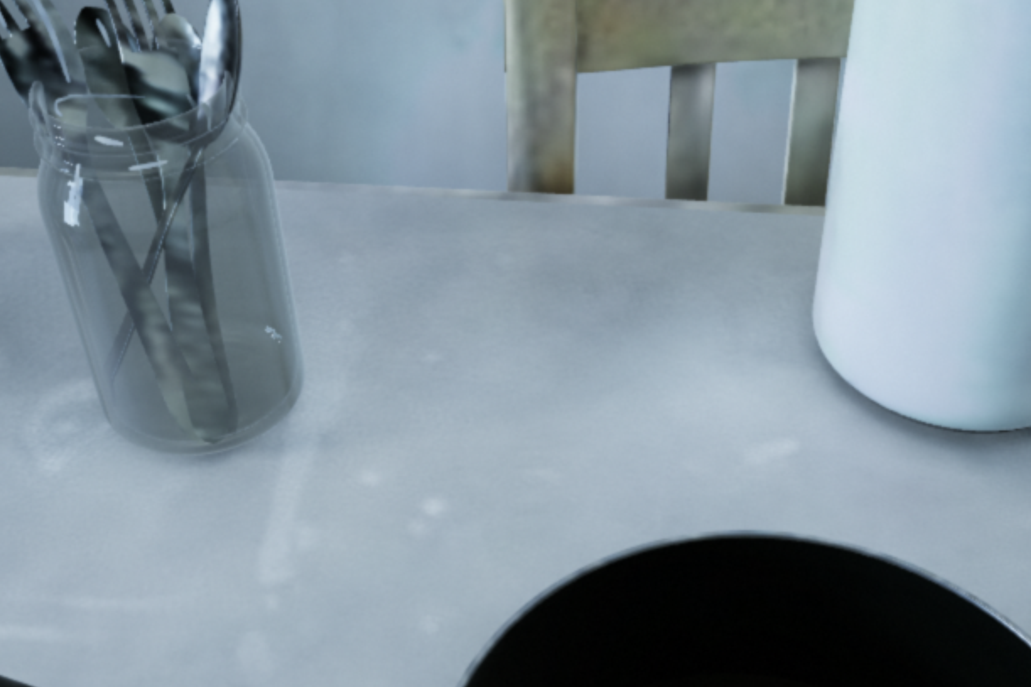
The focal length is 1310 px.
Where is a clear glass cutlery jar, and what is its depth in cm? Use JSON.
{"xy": [178, 250], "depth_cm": 42.8}
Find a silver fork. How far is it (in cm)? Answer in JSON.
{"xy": [49, 61], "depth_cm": 42.8}
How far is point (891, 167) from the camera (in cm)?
44.2
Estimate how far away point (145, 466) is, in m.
0.489
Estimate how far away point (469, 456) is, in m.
0.492
